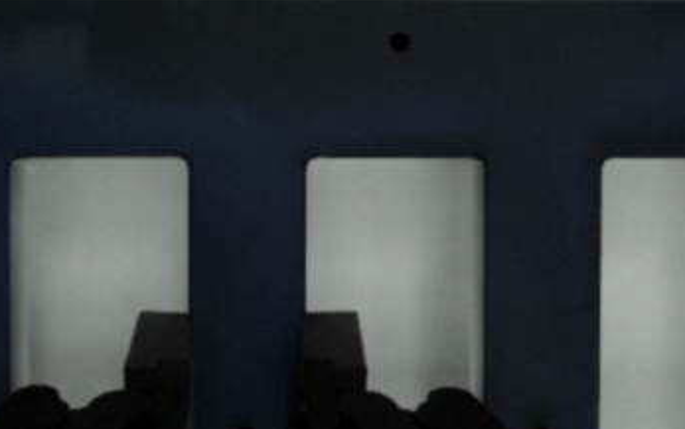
1. Checking: how far is the spot at (285, 309) from the spot at (107, 406)?
A. 3.2 centimetres
B. 1.6 centimetres
C. 6.3 centimetres
A. 3.2 centimetres
2. Checking: how far is the spot at (235, 38) from my camera right now?
A. 70.1 centimetres
B. 36.9 centimetres
C. 19.4 centimetres
C. 19.4 centimetres
3. Tell me the distance from the camera to the spot at (490, 70).
A. 30.7 centimetres
B. 19.6 centimetres
B. 19.6 centimetres
